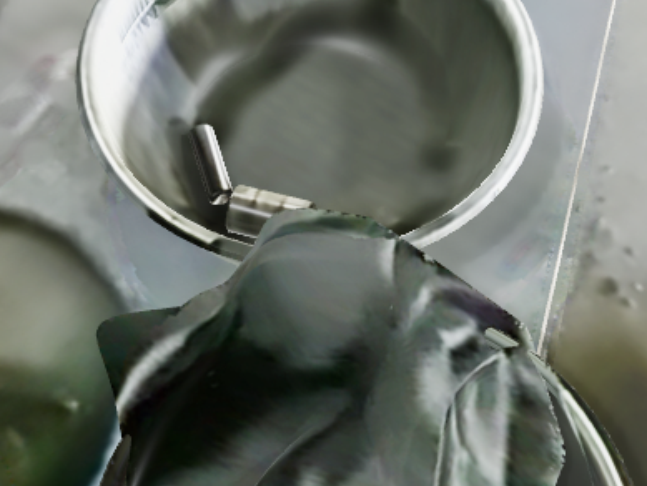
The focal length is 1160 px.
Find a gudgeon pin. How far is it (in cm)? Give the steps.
Pixel: (207, 138)
Opposite edges: (198, 124), (223, 202)
Size in the image = √((223 − 198)² + (202 − 124)²) = 82 px
Real size ≈ 4.4 cm
Depth = focal length × real size / size in the image = 1160 × 4.4 / 82 = 62.2 cm
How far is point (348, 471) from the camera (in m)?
0.443
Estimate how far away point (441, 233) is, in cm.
49.9
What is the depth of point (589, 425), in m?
0.463
